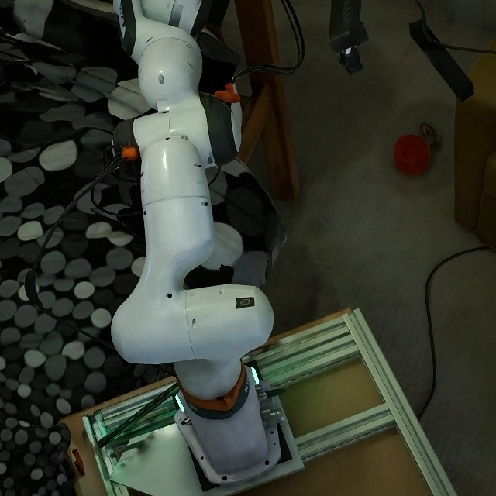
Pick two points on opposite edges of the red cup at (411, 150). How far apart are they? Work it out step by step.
Real size ≈ 11.9 cm
Edge pixels: (411, 134), (411, 174)
Size in the image = 174 − 134 = 40 px
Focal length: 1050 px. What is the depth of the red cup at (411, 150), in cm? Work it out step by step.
Depth = focal length × real size ÷ size in the image = 1050 × 11.9 ÷ 40 = 312.4 cm
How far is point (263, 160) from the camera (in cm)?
317.7
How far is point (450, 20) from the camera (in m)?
3.360
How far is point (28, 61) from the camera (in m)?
2.363
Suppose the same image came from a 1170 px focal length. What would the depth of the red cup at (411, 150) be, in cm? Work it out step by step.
Depth = focal length × real size ÷ size in the image = 1170 × 11.9 ÷ 40 = 348.1 cm
